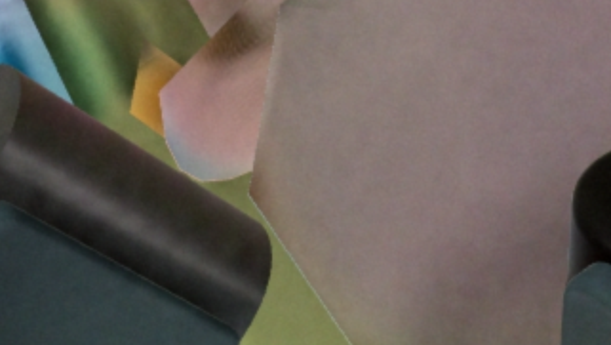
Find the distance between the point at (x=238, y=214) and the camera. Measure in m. ~0.110 metres
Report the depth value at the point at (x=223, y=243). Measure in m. ~0.106 metres
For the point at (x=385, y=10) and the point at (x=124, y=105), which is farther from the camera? the point at (x=124, y=105)
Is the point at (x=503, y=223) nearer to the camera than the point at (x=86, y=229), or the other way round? the point at (x=86, y=229)
